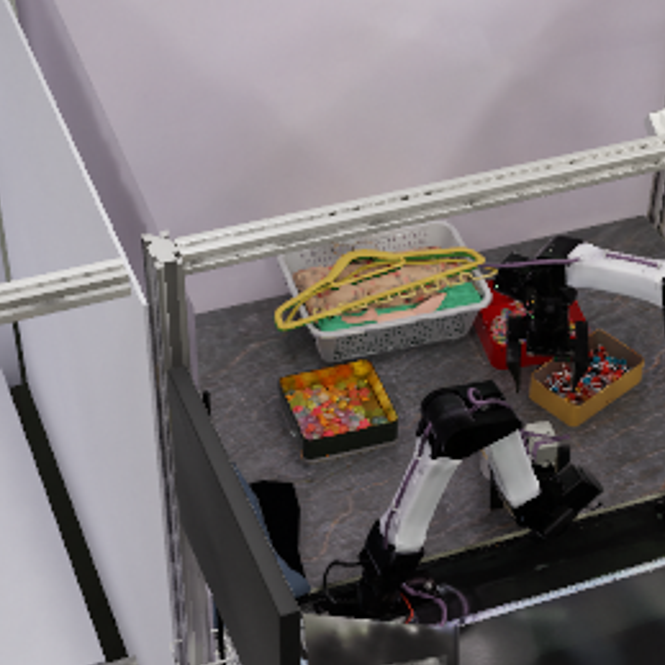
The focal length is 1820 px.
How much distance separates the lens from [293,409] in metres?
3.171

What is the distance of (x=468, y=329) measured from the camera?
10.934 ft

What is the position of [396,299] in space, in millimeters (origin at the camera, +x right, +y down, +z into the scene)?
(116, -60, 3264)

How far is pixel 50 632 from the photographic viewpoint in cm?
282.4

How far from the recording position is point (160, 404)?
2.106m

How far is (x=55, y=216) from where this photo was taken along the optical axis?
248.6cm

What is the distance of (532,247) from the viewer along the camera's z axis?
354.4cm

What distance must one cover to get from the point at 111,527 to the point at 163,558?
16.70 inches

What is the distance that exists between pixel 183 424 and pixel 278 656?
309 millimetres

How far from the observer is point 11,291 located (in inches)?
74.61

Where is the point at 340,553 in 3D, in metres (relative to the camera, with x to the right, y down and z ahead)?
(0.013, 0.359, 2.946)

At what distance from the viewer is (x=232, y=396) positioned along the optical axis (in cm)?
322.4

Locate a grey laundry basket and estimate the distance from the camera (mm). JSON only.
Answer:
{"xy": [322, 340], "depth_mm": 3217}

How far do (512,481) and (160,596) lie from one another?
62.4 cm

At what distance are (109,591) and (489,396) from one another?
0.706 metres
